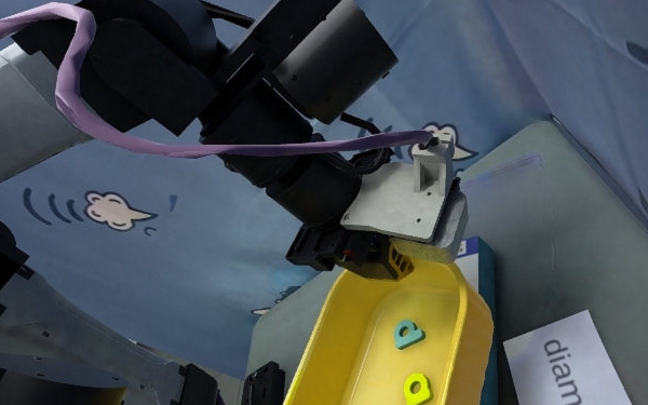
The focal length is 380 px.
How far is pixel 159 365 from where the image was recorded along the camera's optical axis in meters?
0.403

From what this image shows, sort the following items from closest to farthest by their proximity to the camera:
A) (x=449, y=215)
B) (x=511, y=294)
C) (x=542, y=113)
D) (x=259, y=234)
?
(x=449, y=215)
(x=511, y=294)
(x=542, y=113)
(x=259, y=234)

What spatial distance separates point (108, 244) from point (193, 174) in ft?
0.652

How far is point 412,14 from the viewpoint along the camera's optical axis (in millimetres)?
405

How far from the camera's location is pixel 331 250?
253mm

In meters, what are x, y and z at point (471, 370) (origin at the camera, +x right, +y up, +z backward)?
(0.102, -0.117, -0.249)

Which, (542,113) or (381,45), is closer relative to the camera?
(381,45)

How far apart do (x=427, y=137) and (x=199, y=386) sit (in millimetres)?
394

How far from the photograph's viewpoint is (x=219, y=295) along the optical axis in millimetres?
679

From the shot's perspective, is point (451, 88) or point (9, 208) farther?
point (9, 208)

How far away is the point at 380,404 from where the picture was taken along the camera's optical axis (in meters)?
0.324

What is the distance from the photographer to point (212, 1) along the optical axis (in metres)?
0.407

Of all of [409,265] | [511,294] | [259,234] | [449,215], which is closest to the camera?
[449,215]

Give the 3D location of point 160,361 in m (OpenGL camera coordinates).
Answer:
(-0.170, -0.167, -0.410)

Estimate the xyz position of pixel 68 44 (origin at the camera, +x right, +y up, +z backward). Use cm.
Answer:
(-12.0, 7.4, -19.2)

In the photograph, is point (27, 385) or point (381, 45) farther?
point (381, 45)

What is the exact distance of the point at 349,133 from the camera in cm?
48.9

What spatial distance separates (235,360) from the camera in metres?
0.813

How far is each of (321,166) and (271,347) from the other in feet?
1.503

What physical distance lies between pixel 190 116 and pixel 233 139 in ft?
0.092

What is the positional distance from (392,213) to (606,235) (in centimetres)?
22.1

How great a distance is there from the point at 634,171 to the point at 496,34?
0.233 m

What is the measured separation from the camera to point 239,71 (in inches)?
9.16
